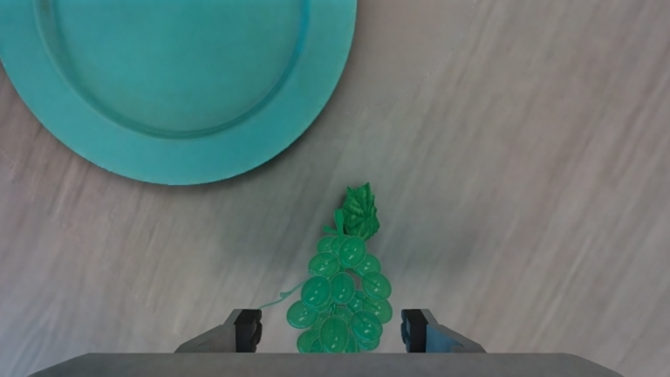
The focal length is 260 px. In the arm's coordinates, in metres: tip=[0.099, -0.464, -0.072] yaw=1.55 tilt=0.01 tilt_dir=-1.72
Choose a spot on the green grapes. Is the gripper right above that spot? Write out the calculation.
Green grapes: pixel (365, 305)
Where the gripper would land: (331, 315)
Error right in the picture: about 0.022 m
Error up in the picture: about -0.003 m
Picture right, in the arm's axes = (cos(yaw), sin(yaw)) = (cos(1.55), sin(1.55)) = (0.021, 1.000)
Picture up, in the arm's axes = (-sin(yaw), cos(yaw)) = (-1.000, 0.021)
Move = error right * picture right + error up * picture up = 0.022 * (0.021, 1.000) + (-0.003) * (-1.000, 0.021) = (0.003, 0.022) m
Target = tip + move = (0.099, -0.464) + (0.003, 0.022) = (0.102, -0.442) m
Length of the move = sqrt(0.003^2 + 0.022^2) = 0.022 m
Lined up (within 0.02 m)? 0.022 >= 0.02, so no
